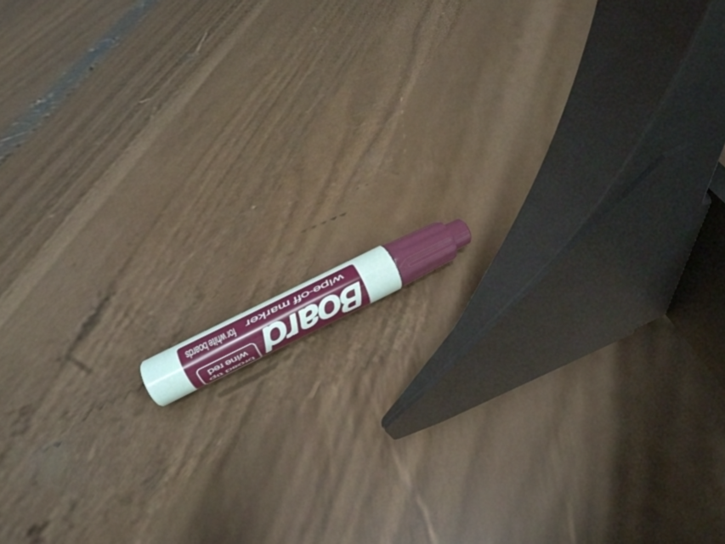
Give me the depth of the point at (63,378).
Options: 179 mm | 263 mm | 122 mm | 83 mm
179 mm
Length of the straight line joining the point at (21,70) and the dark red marker @ (320,292)?
Options: 282 mm | 1250 mm | 761 mm | 463 mm
282 mm
In three-dimensional space, how far apart are the point at (308,388) and the point at (574,351)?
Options: 84 mm | 171 mm | 708 mm | 348 mm
84 mm
